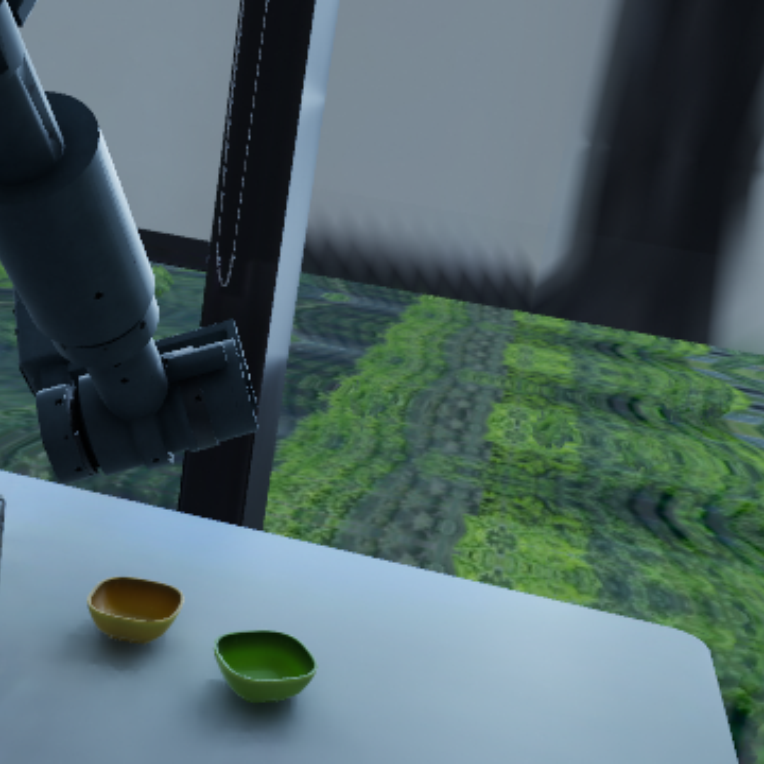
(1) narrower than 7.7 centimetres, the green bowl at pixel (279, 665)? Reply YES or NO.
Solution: NO
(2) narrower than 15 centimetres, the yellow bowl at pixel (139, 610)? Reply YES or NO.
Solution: YES
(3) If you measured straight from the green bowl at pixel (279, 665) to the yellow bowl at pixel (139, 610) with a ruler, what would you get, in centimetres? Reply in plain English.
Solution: The direct distance between the green bowl at pixel (279, 665) and the yellow bowl at pixel (139, 610) works out to 17.0 centimetres.
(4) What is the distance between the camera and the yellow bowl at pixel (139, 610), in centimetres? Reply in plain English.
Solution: The scene depth at the yellow bowl at pixel (139, 610) is 114.9 centimetres.
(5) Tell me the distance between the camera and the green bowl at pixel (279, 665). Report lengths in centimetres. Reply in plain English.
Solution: The green bowl at pixel (279, 665) is at a depth of 107.7 centimetres.
